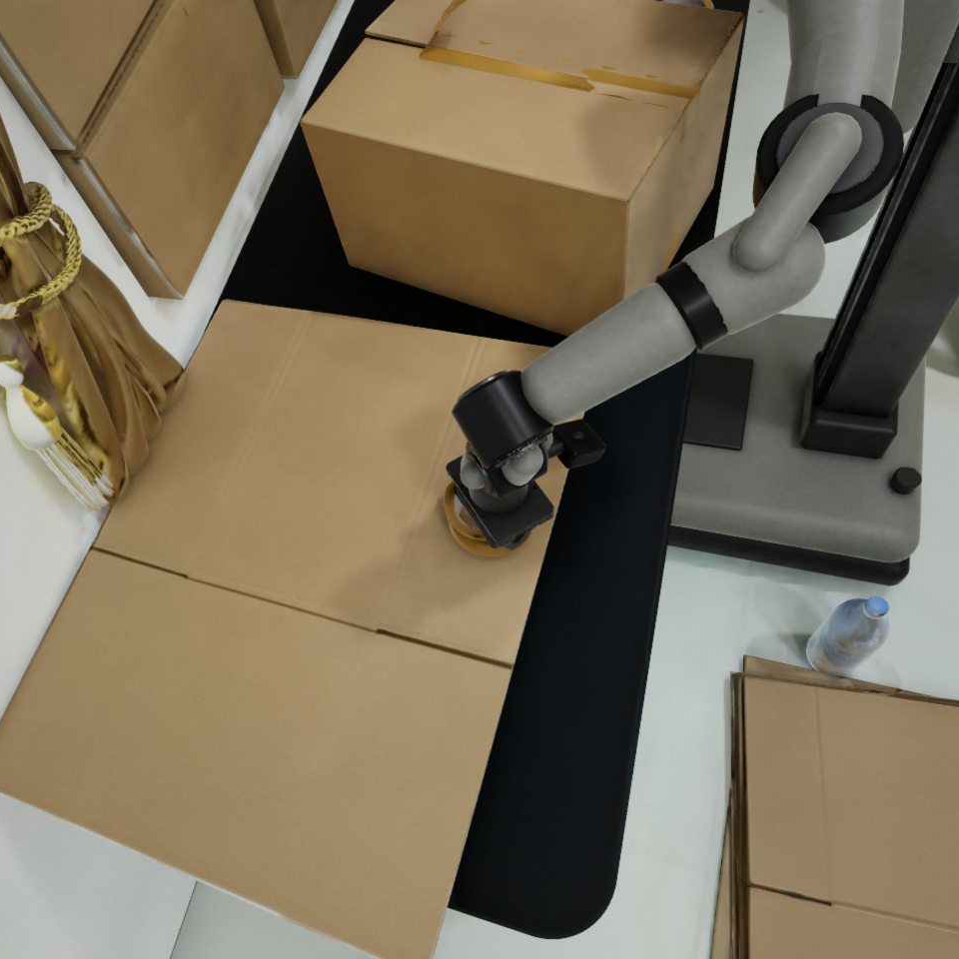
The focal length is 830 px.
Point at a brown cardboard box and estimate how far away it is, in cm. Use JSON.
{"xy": [545, 241], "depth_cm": 93.9}
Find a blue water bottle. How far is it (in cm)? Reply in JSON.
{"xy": [838, 655], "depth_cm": 135.3}
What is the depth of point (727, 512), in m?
1.440
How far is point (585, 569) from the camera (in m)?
0.917
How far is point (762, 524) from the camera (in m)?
1.424
